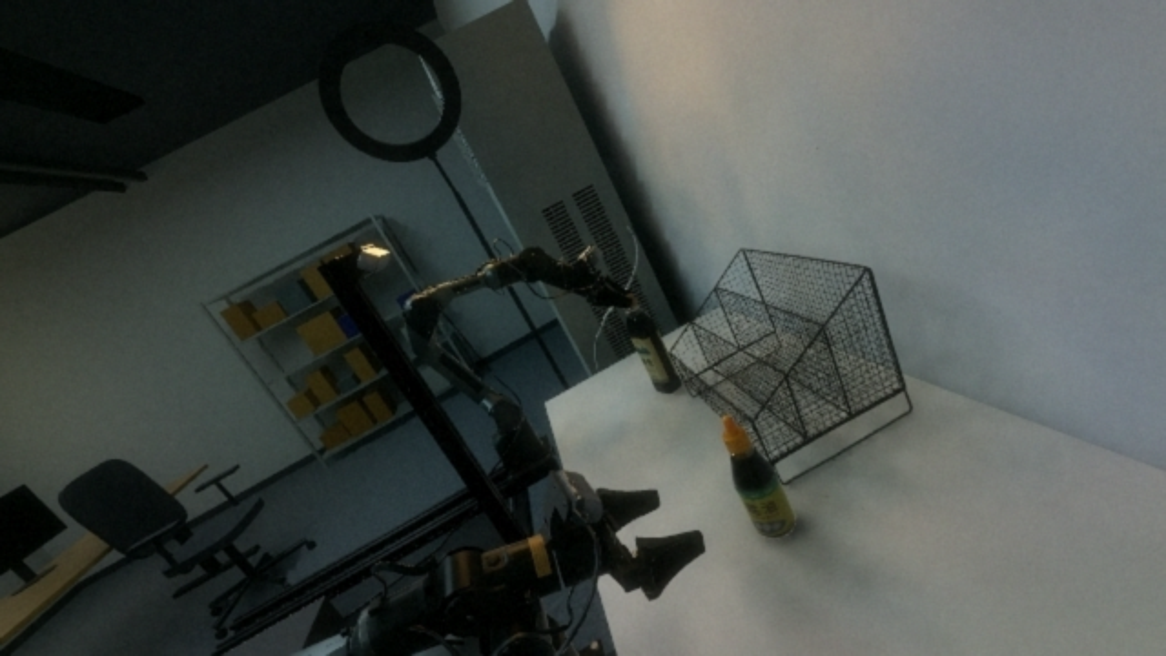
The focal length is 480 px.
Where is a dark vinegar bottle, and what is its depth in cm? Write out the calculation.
Pixel: (656, 363)
Endpoints: (632, 307), (672, 393)
Size in the image = √((672 − 632)² + (393 − 307)²) = 95 px
Actual size ≈ 21.7 cm
Depth = focal length × actual size ÷ size in the image = 480 × 21.7 ÷ 95 = 109.6 cm
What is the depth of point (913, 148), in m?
0.56
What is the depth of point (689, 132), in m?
1.04
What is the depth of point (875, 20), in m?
0.52
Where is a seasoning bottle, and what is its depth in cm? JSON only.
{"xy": [755, 489], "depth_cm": 59.7}
